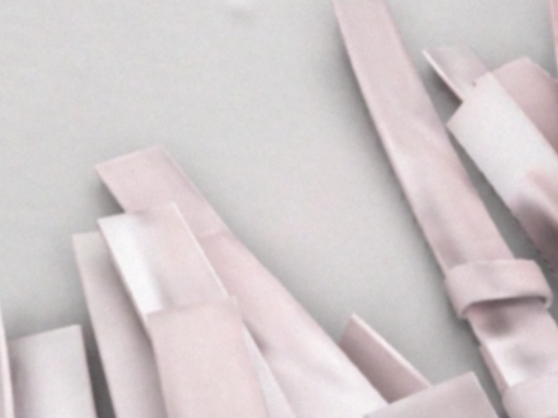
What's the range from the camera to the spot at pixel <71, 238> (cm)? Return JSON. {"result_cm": 27.9}
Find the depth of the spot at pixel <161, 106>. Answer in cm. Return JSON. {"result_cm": 32.2}
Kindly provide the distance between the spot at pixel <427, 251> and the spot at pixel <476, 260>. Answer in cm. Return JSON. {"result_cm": 1.2}
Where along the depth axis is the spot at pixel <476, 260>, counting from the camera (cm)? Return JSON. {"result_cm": 29.6}
